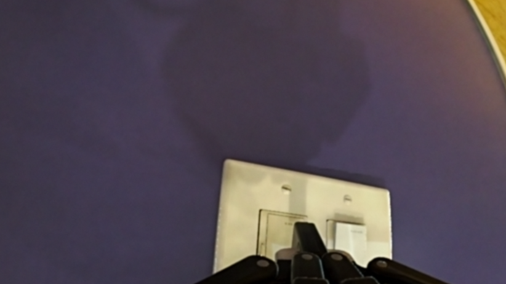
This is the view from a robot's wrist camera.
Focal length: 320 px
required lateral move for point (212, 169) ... left
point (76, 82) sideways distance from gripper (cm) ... left: 14.1
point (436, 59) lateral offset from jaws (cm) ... right: 21.0
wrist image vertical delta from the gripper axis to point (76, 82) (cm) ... up: 9.0
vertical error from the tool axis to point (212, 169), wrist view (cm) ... up: 3.1
